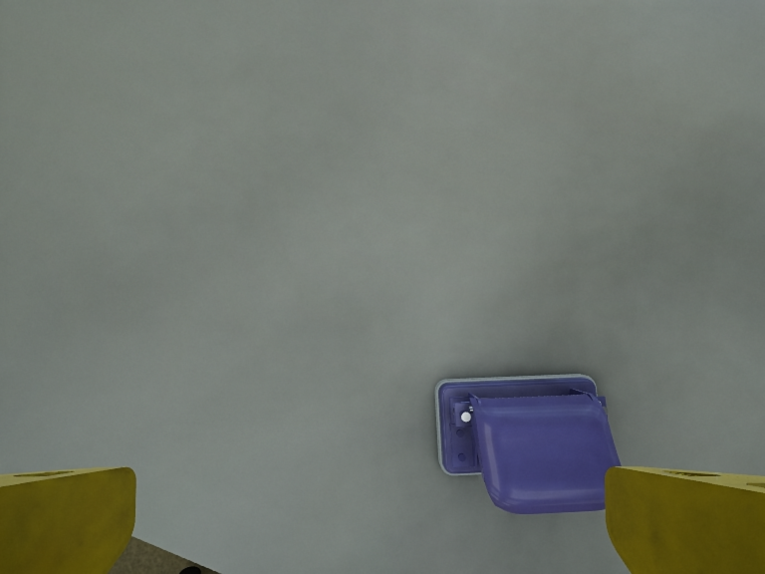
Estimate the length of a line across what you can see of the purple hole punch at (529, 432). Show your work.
True span ≈ 7.2 cm
Endpoints: (527, 379), (533, 514)
Span in pixels = √((533 - 527)² + (514 - 379)²) = 135 px
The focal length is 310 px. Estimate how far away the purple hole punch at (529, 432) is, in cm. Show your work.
Distance from the camera = focal length × true span / span in pixels = 310 × 7.2 / 135 = 16.5 cm
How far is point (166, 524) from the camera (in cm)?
19.5
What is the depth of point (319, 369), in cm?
20.9
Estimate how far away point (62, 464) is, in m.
0.20
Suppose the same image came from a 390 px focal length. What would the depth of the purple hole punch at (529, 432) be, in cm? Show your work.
Distance from the camera = focal length × true span / span in pixels = 390 × 7.2 / 135 = 20.8 cm
